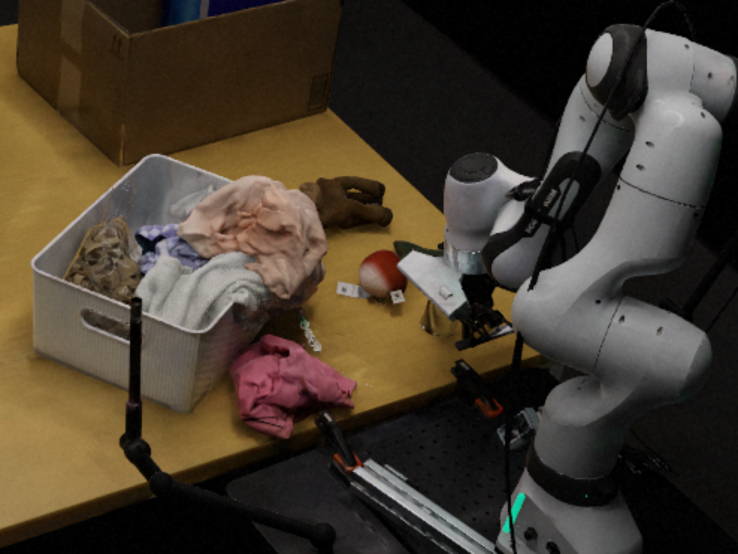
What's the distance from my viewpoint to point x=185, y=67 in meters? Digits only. 2.96
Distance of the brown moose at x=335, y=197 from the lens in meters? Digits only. 2.92
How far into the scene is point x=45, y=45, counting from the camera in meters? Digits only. 3.08
